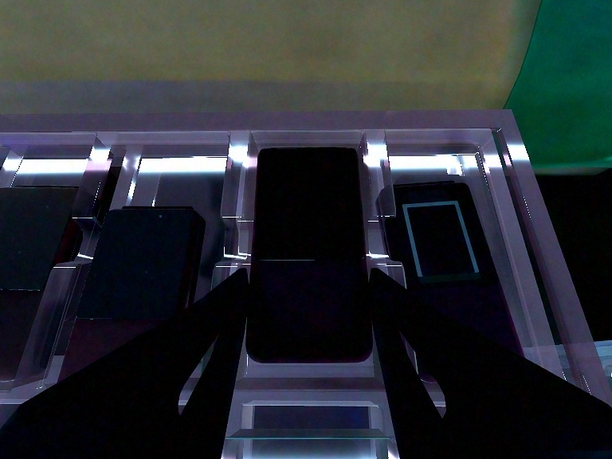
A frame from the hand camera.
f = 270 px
**Could you figure out which of the rounded rectangular slab at column 323, row 327 and point column 562, row 173 is farther away?**
point column 562, row 173

**Next, the distance between point column 507, row 26 and the rounded rectangular slab at column 323, row 327.**
0.221m

**Compare the depth of point column 118, row 60 and point column 173, row 418; which is closer to the camera?**
point column 173, row 418

**point column 458, row 17 further than 0.4m from cam
(yes/no)**
no

**Estimate the distance that separates point column 562, row 173 and point column 458, row 17.**
0.304m

**How far is point column 421, row 219 from me, looking through this camera?**
0.150m

